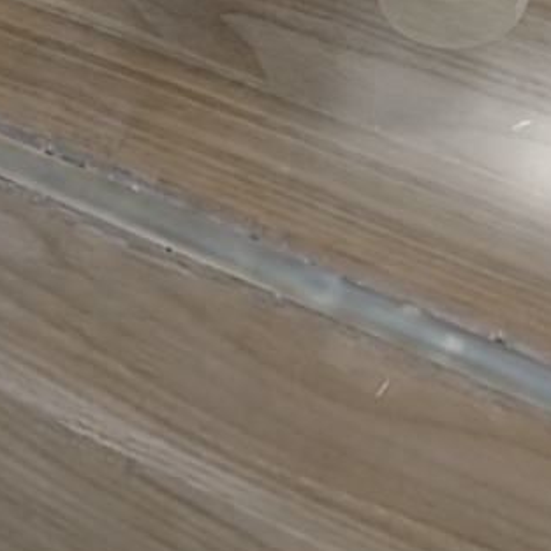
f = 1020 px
In three-dimensional space, how far apart are the spot at (224, 199) and the spot at (342, 67)? (in m) Roughly is fine.
0.08 meters.
If I'm looking through this camera, how far away is the spot at (342, 67)? (in m) Roughly is fine.
0.47 meters.
What's the depth to the spot at (356, 484)? (in m) Roughly is fine.
0.45 meters.
